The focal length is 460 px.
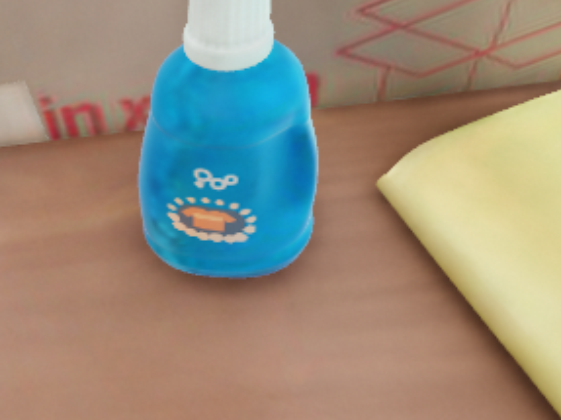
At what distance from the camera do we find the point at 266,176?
161 mm

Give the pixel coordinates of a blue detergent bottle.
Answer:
(194,151)

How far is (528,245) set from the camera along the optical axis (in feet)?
0.73

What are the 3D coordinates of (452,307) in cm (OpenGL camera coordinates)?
(5.8, -3.6, -21.3)

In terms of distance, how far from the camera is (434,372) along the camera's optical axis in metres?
0.20

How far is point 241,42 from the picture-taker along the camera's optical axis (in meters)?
0.12

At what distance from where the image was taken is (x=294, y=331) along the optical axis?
0.20 metres

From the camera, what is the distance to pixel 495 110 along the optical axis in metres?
0.29

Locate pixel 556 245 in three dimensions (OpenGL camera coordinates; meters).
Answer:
(0.097, -0.011, -0.226)

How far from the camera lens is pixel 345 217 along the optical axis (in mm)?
232

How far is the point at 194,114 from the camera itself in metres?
0.13
